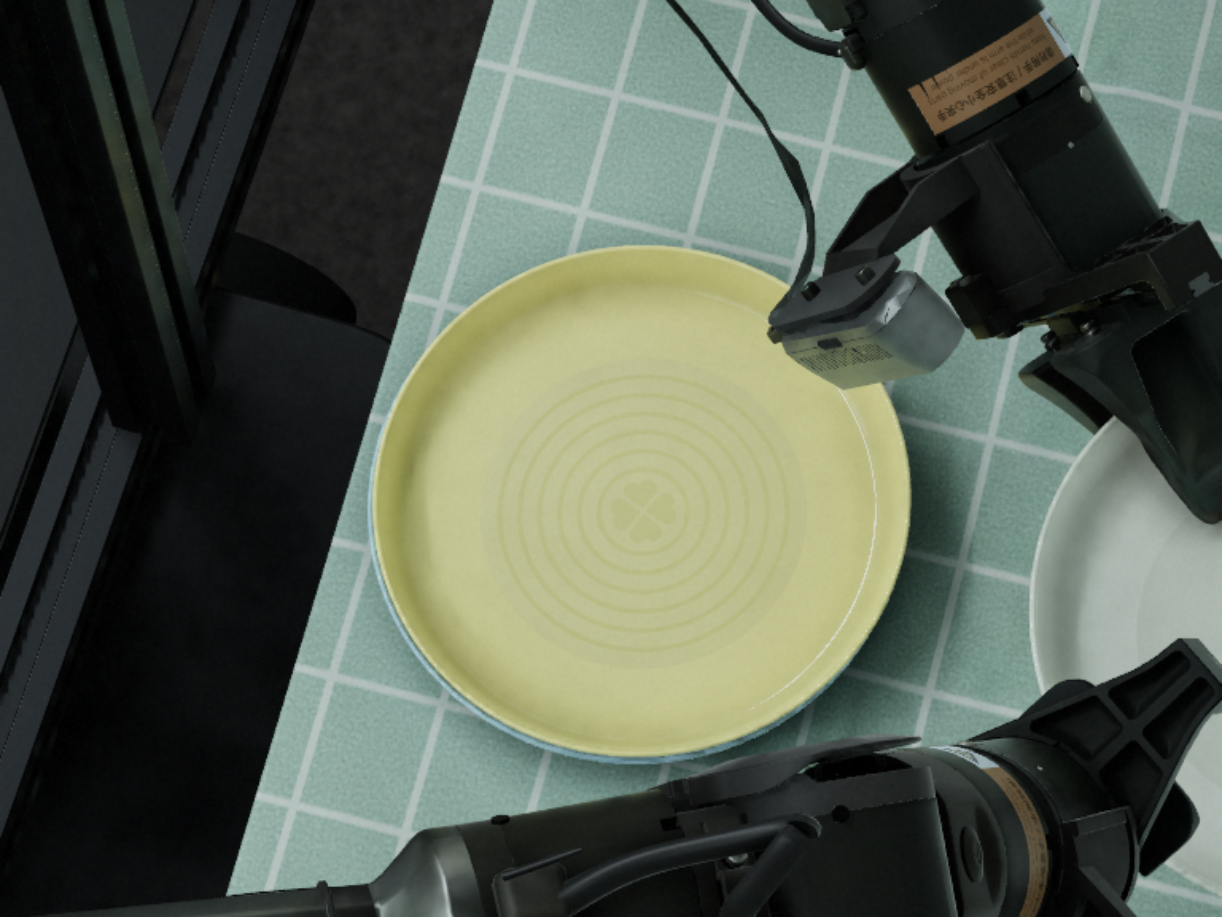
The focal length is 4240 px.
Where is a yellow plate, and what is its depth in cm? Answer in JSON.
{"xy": [651, 408], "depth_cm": 147.3}
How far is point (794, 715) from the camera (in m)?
1.450
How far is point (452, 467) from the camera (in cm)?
147.1
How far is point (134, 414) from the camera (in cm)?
149.9
